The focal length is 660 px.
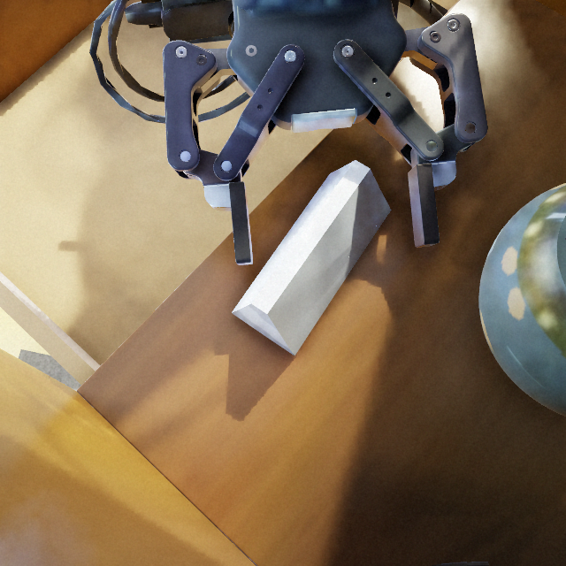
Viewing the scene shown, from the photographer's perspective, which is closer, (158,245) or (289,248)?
(289,248)

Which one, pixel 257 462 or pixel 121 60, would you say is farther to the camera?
pixel 121 60

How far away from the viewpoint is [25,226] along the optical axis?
0.479 metres

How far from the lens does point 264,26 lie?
302 millimetres

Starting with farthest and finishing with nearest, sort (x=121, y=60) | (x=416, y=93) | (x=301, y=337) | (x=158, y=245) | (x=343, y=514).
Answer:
(x=121, y=60)
(x=158, y=245)
(x=416, y=93)
(x=301, y=337)
(x=343, y=514)

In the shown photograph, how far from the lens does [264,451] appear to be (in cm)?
30.4

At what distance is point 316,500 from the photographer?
296 millimetres

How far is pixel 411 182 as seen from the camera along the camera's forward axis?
31.6 centimetres

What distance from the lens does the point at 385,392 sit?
311 millimetres

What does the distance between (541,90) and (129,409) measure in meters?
0.279

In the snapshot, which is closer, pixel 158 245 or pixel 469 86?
pixel 469 86

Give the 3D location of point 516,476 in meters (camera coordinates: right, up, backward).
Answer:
(0.105, -0.087, -0.295)

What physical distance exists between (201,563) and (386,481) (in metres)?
0.127

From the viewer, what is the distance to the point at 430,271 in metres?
0.331

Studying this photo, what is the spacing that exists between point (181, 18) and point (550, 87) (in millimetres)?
214

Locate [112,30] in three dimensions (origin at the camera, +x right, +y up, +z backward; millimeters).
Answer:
(-89, 132, -342)

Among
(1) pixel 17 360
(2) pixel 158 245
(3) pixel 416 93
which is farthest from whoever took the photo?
(2) pixel 158 245

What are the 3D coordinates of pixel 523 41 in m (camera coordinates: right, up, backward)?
(0.139, 0.139, -0.378)

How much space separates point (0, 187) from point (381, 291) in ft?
1.039

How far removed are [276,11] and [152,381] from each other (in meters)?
0.183

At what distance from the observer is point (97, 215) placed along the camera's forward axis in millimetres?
480

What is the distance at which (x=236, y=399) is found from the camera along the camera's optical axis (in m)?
0.314

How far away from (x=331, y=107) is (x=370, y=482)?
0.563ft
